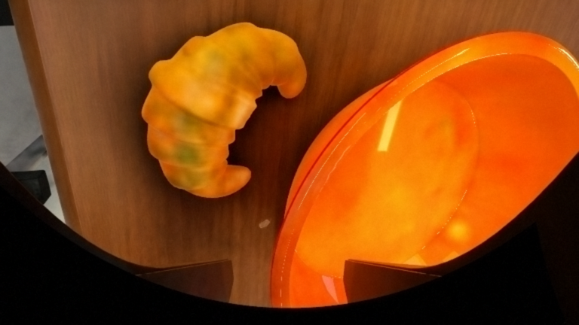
Question: Given 120 millimetres, is the lumpy toy at pixel <228, 71> nearer the camera than that?
Answer: Yes.

Question: Tell me how far into the scene pixel <322, 241> sits, measured from the camera.
Answer: 155 millimetres.

Question: Tell me the distance from the camera to pixel <222, 123>.
Answer: 87 millimetres.

Question: Can you tell how far pixel <129, 152> is from the camera?
Answer: 103 millimetres.

Question: How far off is pixel <350, 4> from whoever took this picture?
Answer: 109 millimetres.

Question: Pixel <38, 191> vs pixel <430, 82>: is the first one nearer the camera?
Answer: No.

